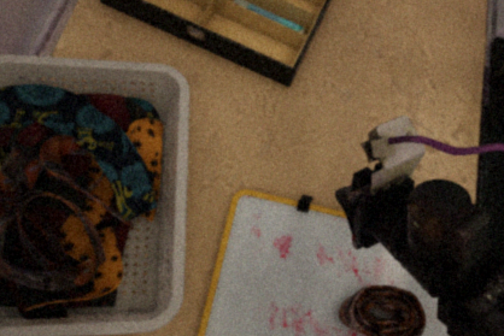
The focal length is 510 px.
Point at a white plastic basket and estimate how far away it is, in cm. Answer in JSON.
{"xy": [170, 242], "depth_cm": 61.3}
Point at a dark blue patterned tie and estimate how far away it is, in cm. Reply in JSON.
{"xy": [139, 194], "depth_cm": 62.3}
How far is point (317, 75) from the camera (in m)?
0.861
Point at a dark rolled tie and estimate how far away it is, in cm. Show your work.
Position in the image: (412, 324)
Edge pixels: (337, 315), (425, 315)
Size in the image = 425 - 337 = 88 px
Actual size: about 11.5 cm
Depth = focal length * actual size / size in the image = 510 * 11.5 / 88 = 66.6 cm
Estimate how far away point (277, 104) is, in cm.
82.2
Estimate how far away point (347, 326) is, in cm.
67.9
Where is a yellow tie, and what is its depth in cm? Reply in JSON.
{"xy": [115, 271], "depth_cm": 61.7}
